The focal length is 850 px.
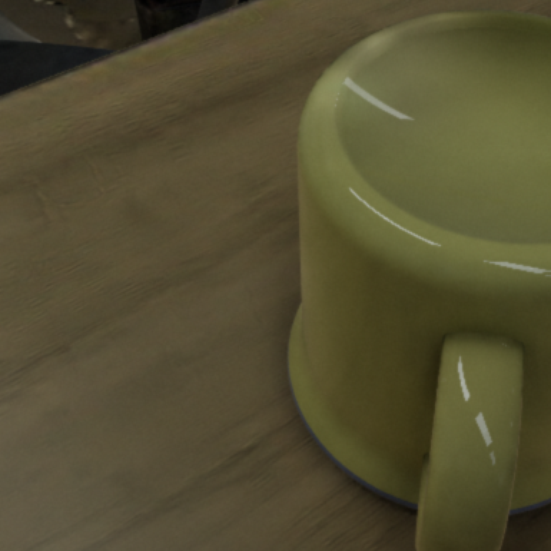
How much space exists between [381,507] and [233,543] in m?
0.037

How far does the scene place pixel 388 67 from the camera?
0.598 ft

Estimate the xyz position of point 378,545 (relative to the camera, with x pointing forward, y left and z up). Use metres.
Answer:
(0.203, -0.025, -0.065)

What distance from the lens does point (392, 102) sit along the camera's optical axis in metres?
0.175

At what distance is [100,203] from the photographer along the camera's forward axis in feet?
0.925

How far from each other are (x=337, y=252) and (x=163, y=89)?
174 mm

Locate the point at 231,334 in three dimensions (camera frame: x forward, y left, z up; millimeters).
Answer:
(246, 12, -17)

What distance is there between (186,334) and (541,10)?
20.7 cm

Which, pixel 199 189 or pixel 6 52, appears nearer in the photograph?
pixel 199 189

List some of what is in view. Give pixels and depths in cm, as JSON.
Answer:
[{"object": "yellow cup", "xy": [460, 216], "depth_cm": 15.4}]

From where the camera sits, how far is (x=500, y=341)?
0.153 meters

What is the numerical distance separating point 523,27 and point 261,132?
0.127 meters

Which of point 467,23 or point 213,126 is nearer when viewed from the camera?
point 467,23

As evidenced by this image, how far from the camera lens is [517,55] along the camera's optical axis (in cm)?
18.4

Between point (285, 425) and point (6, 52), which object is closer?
point (285, 425)

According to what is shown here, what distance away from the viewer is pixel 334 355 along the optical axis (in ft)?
0.628

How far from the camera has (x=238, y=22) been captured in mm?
343

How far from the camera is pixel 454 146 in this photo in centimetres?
16.6
